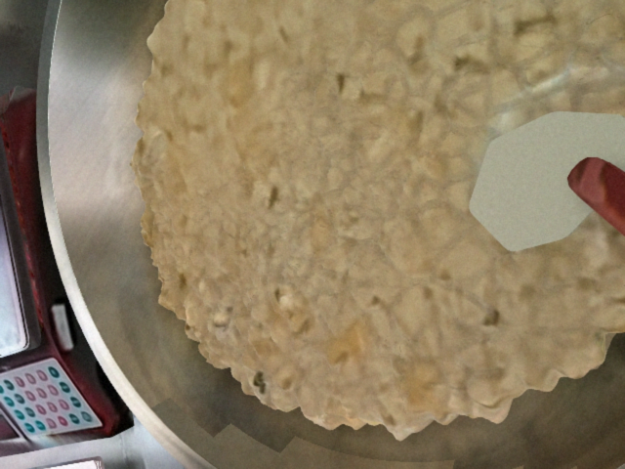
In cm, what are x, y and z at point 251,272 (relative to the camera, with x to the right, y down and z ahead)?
(-3.9, 2.4, 38.6)

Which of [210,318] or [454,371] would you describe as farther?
[210,318]

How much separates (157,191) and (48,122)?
9.1 cm

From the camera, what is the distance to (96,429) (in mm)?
566

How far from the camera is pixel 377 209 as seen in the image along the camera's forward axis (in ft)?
1.130

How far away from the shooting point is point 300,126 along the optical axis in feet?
1.208

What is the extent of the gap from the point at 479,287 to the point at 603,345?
0.207 feet

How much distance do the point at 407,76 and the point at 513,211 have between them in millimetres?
96

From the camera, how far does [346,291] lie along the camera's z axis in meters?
0.353

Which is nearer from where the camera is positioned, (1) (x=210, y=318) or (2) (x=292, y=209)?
(2) (x=292, y=209)

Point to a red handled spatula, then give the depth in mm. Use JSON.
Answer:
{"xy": [540, 189], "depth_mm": 286}

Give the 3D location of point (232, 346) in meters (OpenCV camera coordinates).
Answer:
(-0.052, 0.073, 0.397)

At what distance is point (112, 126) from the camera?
456 mm

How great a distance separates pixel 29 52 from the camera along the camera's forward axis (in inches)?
26.07

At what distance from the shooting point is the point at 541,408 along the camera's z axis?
1.029ft

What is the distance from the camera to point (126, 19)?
17.42 inches

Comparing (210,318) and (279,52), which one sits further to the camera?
(210,318)

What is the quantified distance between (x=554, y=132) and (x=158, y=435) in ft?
0.950
